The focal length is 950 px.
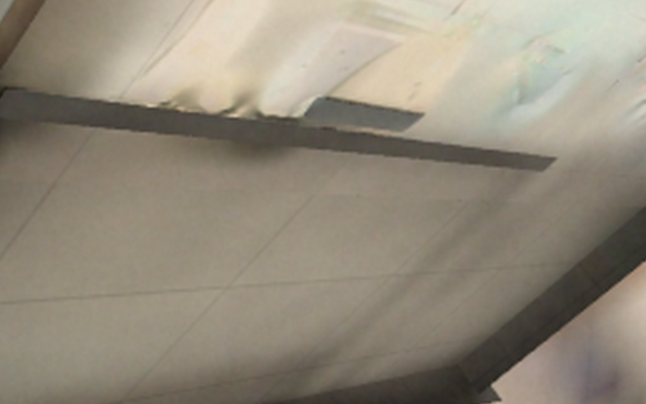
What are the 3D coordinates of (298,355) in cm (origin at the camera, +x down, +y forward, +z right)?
(29.1, 184.6, -5.1)

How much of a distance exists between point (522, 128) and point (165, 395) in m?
0.734

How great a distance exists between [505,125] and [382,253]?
0.309 m

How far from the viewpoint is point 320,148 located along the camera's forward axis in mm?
1208

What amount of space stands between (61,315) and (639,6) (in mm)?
920

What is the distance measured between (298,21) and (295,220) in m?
0.440

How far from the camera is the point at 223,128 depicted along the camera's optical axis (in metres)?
1.039

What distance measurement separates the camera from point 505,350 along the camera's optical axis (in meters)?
2.587

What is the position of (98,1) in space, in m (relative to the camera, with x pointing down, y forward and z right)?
(-0.169, 0.771, -0.188)

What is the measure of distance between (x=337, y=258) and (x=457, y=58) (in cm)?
44.9

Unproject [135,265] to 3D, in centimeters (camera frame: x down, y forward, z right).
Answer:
(8.1, 118.8, -23.6)

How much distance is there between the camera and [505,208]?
5.970 ft

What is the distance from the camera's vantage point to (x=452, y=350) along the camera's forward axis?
2.504 meters

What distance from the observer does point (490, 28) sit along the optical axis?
1.214m

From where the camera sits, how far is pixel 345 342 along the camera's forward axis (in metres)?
1.949

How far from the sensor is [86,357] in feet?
4.347

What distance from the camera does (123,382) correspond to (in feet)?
4.838
